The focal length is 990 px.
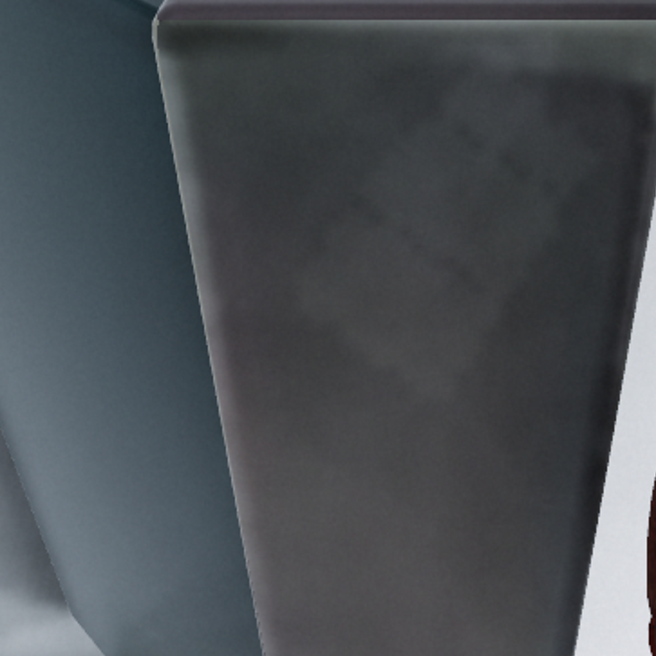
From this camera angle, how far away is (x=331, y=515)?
0.08m

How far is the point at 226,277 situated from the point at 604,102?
0.99 inches

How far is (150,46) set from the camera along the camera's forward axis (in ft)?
0.24

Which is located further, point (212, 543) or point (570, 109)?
point (212, 543)

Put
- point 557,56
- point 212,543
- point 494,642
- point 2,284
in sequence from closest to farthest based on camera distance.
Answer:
point 557,56 → point 494,642 → point 212,543 → point 2,284

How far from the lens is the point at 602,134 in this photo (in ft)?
0.18

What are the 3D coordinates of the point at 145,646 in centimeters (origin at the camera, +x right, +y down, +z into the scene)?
(-3.0, 5.3, 16.3)

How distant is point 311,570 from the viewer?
0.263ft

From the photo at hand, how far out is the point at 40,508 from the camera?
181mm

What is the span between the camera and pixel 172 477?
111 mm

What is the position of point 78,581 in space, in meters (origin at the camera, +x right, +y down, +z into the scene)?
(-0.046, 0.047, 0.184)

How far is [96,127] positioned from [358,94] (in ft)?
0.12

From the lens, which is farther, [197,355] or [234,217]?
[197,355]

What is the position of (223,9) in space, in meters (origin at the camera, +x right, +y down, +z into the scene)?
(-0.005, -0.017, 0.055)

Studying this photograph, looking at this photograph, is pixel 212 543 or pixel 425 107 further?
pixel 212 543

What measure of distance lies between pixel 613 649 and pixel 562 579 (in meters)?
0.43

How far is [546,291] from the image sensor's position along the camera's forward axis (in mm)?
62

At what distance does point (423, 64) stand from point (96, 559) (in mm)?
127

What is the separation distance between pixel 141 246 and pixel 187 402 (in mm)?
16

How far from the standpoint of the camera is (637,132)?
0.06m

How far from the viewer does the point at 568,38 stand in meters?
0.05

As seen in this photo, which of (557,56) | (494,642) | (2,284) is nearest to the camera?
(557,56)
